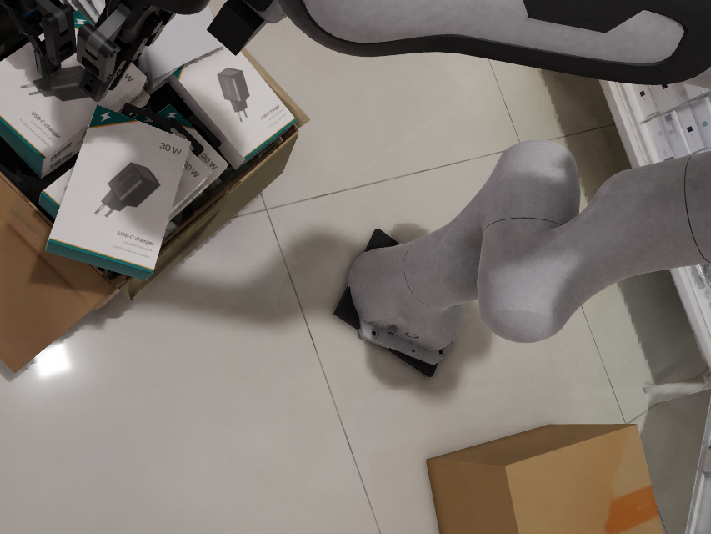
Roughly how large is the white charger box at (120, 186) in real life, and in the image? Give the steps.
Real size ~ 17.2 cm
Edges: (97, 266), (143, 109)
Size in the image = sqrt((143 - 97)**2 + (266 - 109)**2) = 164 px
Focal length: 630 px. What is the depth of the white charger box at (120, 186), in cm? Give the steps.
Depth = focal length * real size / size in the image = 630 * 17.2 / 164 = 66.1 cm
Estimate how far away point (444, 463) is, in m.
0.979
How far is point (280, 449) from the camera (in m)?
0.912
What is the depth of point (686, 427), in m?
1.350
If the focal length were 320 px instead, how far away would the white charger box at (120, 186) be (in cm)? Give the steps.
Depth = focal length * real size / size in the image = 320 * 17.2 / 164 = 33.6 cm
